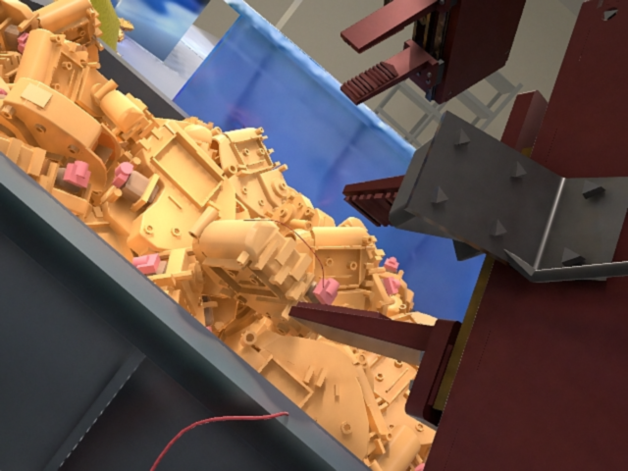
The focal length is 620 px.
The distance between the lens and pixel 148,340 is 25.4 cm.
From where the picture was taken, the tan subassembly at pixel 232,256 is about 29.8 cm away.
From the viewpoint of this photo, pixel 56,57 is 43.4 cm away.
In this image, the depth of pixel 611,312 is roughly 12.8 cm.
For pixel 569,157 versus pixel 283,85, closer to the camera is pixel 569,157.
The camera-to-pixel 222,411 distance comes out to 25.5 cm.
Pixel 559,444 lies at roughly 12.2 cm from the camera.
